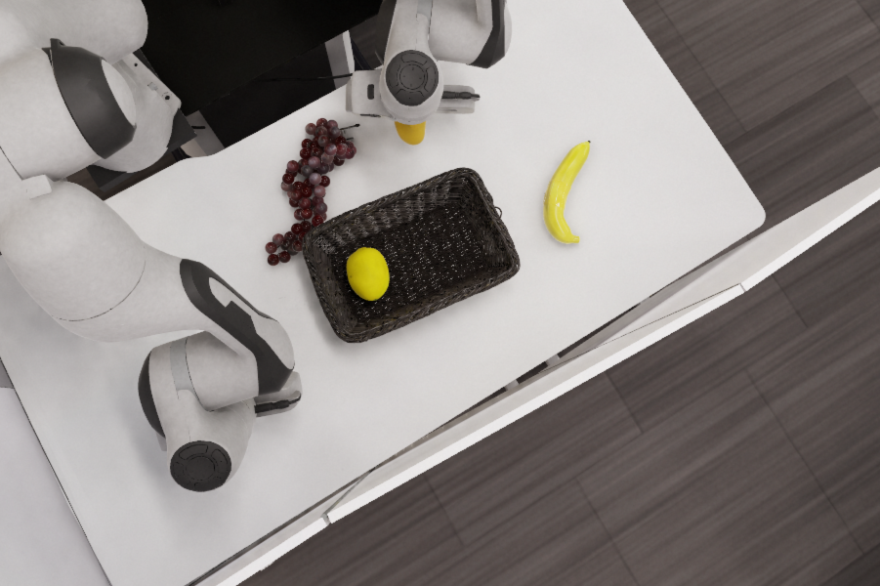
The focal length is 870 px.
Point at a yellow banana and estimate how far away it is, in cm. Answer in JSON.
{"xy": [555, 199], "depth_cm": 142.6}
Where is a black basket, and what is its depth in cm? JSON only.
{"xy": [353, 230], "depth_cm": 137.9}
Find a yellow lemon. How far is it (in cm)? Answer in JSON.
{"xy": [369, 279], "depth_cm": 133.9}
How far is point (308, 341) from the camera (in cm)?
137.8
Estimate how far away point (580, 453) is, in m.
2.081
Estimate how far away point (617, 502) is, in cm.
205.8
